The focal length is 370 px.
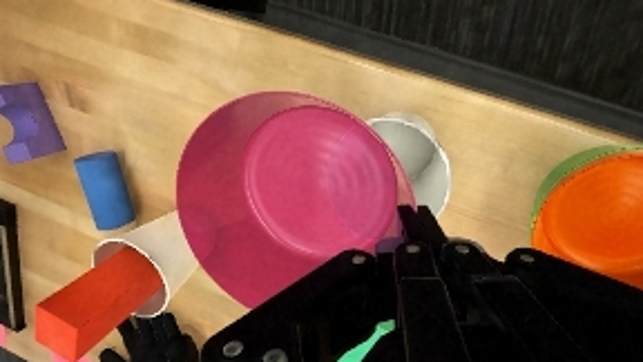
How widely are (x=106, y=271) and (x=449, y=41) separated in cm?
115.9

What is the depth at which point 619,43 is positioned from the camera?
39.96 inches

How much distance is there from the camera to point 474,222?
0.999 ft

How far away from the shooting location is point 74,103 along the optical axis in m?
0.394

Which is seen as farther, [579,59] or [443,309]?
[579,59]

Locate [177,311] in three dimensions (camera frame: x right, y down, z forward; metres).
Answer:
(-0.174, 0.158, 0.460)

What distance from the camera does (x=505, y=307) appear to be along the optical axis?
0.279 ft

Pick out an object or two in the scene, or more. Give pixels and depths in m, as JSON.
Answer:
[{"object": "purple block", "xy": [27, 106], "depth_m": 0.388}, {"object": "red block", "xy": [101, 307], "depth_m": 0.275}, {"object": "black bar", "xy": [3, 305], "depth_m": 0.549}]

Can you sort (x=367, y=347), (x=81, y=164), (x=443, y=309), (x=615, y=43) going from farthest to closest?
(x=615, y=43) → (x=81, y=164) → (x=367, y=347) → (x=443, y=309)

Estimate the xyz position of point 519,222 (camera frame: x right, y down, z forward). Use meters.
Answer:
(0.160, 0.033, 0.293)

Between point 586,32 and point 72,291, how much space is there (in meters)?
1.317

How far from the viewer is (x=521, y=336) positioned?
0.077 m

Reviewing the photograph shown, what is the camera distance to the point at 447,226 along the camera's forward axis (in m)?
0.313

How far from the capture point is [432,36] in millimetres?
1169

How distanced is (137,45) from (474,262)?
13.90 inches

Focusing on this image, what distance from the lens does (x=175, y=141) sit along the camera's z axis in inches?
14.60

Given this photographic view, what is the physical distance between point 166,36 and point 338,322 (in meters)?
0.311

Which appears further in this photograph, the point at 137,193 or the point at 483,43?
the point at 483,43
